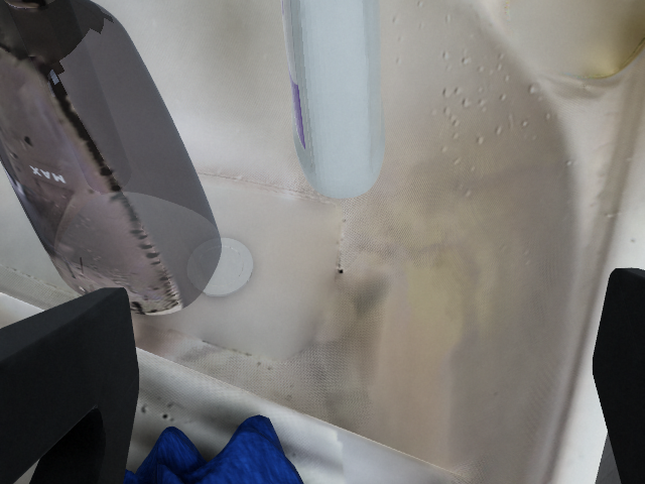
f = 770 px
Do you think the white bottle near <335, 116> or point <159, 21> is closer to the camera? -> white bottle near <335, 116>
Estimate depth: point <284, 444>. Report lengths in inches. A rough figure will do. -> 15
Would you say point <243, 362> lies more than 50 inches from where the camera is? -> No
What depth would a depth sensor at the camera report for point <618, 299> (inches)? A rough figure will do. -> 3
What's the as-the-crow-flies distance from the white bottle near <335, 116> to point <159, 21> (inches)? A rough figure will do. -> 13
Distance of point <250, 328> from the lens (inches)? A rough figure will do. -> 22
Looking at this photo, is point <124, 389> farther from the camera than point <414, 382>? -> No
